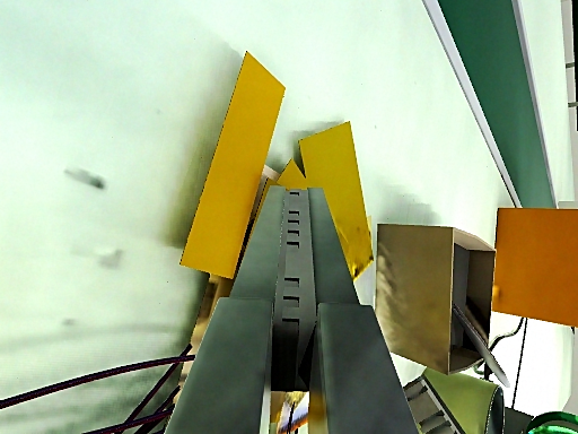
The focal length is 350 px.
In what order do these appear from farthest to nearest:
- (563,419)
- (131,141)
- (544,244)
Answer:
(544,244), (563,419), (131,141)

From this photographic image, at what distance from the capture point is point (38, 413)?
0.104m

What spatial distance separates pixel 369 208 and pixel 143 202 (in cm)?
16.6

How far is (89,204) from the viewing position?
0.367 ft

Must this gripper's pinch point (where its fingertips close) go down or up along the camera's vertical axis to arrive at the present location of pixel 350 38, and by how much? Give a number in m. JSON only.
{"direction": "up", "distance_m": 0.112}

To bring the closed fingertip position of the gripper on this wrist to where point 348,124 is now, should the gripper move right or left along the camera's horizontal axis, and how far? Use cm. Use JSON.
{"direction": "right", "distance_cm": 3.5}

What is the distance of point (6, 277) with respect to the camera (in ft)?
0.317

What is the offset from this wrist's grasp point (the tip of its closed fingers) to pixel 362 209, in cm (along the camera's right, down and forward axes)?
(4.7, -0.4, 15.1)

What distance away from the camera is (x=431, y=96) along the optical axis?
33.4cm

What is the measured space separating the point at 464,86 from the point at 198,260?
0.397 metres

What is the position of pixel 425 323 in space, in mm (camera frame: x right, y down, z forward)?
(92, 72, 238)

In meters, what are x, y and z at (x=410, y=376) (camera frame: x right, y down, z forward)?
(0.111, 0.146, 0.321)

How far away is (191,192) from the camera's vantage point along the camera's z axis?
0.140 metres

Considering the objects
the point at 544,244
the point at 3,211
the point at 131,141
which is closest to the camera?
the point at 3,211

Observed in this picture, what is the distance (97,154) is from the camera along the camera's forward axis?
11.3cm

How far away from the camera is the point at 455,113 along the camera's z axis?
0.391 metres

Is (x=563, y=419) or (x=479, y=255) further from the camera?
(x=563, y=419)

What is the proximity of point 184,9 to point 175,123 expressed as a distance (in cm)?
4.4

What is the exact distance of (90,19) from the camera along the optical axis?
11.0 cm

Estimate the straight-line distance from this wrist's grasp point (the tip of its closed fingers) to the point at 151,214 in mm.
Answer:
69

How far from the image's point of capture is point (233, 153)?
0.440 ft

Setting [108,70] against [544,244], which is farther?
[544,244]

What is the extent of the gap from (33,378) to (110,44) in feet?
0.344

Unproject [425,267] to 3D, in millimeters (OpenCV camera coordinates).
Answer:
(92, 34, 237)

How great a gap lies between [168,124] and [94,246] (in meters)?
0.051

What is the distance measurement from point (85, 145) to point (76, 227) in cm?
2.6

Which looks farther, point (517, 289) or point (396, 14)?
point (517, 289)
